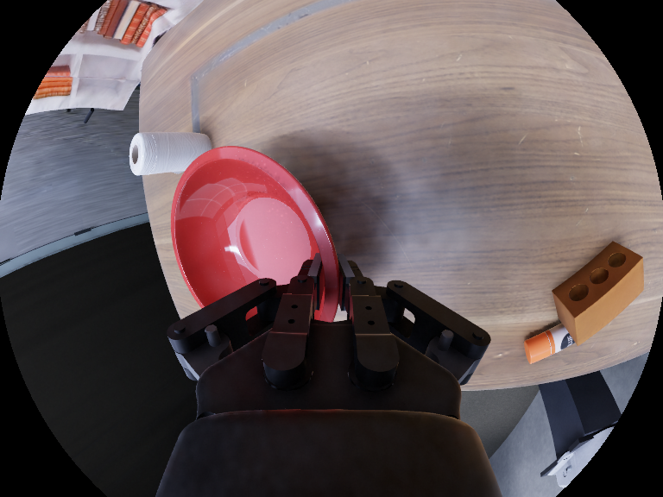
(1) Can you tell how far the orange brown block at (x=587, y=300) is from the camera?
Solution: 0.104 metres
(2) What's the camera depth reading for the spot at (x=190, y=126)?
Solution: 0.256 metres
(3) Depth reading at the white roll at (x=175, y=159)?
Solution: 0.205 metres
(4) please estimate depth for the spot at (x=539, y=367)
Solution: 0.172 metres
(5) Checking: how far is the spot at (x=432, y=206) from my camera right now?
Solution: 0.182 metres
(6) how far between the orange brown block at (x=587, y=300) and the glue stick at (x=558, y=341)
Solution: 0.060 metres
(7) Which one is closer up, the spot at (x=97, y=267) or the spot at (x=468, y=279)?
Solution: The spot at (x=468, y=279)
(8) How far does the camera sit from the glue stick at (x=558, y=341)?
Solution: 0.137 metres
